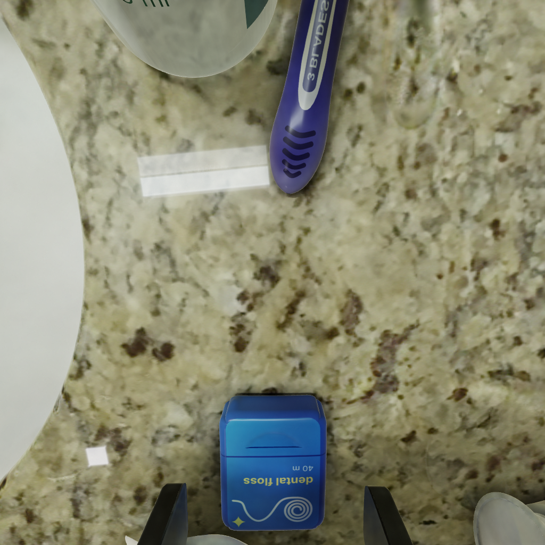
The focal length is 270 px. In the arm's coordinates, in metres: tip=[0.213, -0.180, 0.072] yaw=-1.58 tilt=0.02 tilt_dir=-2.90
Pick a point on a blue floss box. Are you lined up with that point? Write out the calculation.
Blue floss box: at (289, 475)
Where the gripper would land: (275, 470)
Offset right in the picture ≈ 0.005 m
Offset up in the picture ≈ -0.002 m
Picture right, in the arm's axes = (cos(yaw), sin(yaw)) = (cos(-1.58), sin(-1.58)) = (-0.009, -1.000)
Picture up, in the arm's axes = (-sin(yaw), cos(yaw)) = (1.000, -0.009)
Move = offset right * picture right + offset up * picture up = 0.005 * (-0.009, -1.000) + (-0.002) * (1.000, -0.009) = (-0.002, -0.005) m
New position = tip + move = (0.213, -0.180) + (-0.002, -0.005) = (0.211, -0.185) m
Distance to move = sqrt((-0.002)^2 + (-0.005)^2) = 0.005 m
Lined up (within 0.02 m)? 0.005 < 0.02, so yes
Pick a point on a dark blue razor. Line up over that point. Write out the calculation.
Dark blue razor: at (303, 98)
Where the gripper would land: (275, 470)
Offset right in the picture ≈ 0.009 m
Offset up in the picture ≈ 0.129 m
Picture right, in the arm's axes = (cos(yaw), sin(yaw)) = (cos(-1.58), sin(-1.58)) = (-0.009, -1.000)
Picture up, in the arm's axes = (-sin(yaw), cos(yaw)) = (1.000, -0.009)
Move = offset right * picture right + offset up * picture up = 0.009 * (-0.009, -1.000) + 0.129 * (1.000, -0.009) = (0.129, -0.010) m
New position = tip + move = (0.213, -0.180) + (0.129, -0.010) = (0.342, -0.190) m
Distance to move = sqrt(0.129^2 + (-0.010)^2) = 0.129 m
Lined up already (within 0.02 m)? 0.129 >= 0.02, so no
